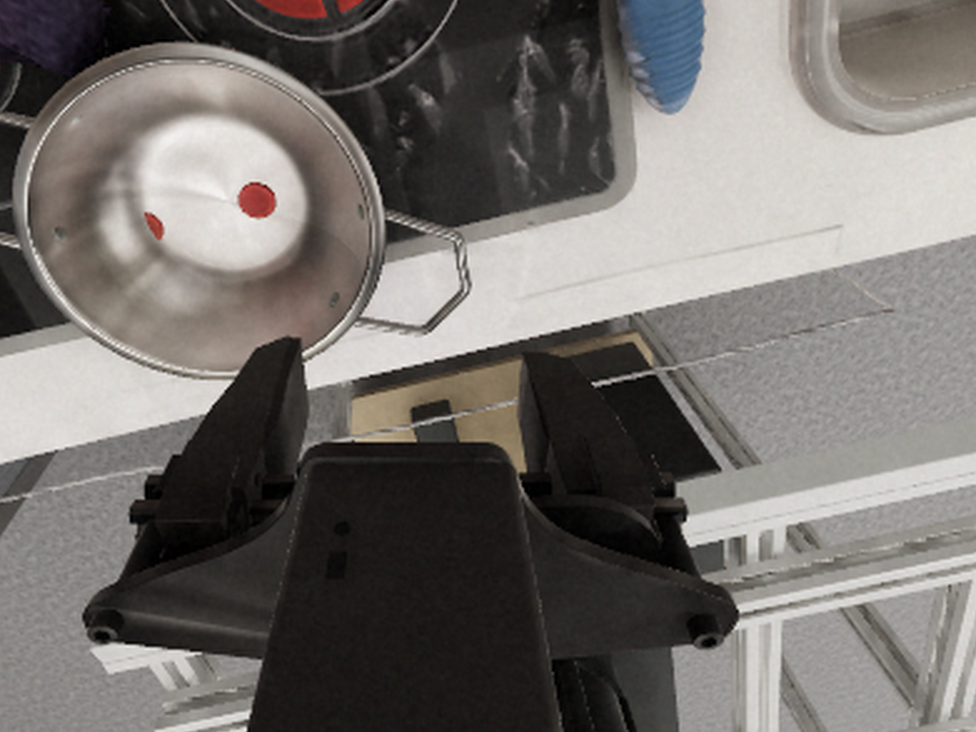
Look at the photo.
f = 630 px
The sideways and vertical offset from the gripper's axis to the blue handled spoon at (x=662, y=13) is 6.7 cm right and 8.1 cm up.
Lining up the fingers on the silver metal bowl at (x=243, y=118) means moving them 5.1 cm left and 5.3 cm up.
The lateral offset of the point at (x=43, y=328) from the gripper fingertips is 12.8 cm left.
The axial distance from the jaws to the blue handled spoon at (x=662, y=13) is 5.5 cm.
